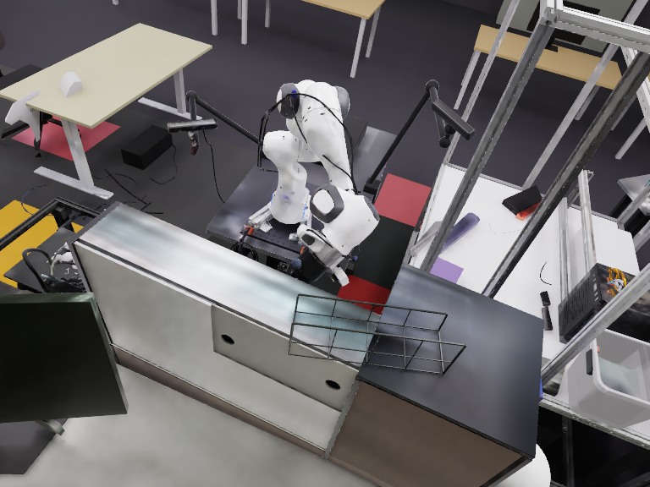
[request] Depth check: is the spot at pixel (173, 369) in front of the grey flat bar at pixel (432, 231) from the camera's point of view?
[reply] Yes.
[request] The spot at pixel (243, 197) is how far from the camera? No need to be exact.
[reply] 7ft.
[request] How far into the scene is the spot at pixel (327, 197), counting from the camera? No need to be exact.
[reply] 3ft.
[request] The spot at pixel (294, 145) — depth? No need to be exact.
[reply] 5ft.
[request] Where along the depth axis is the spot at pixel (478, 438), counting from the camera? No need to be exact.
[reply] 2ft.
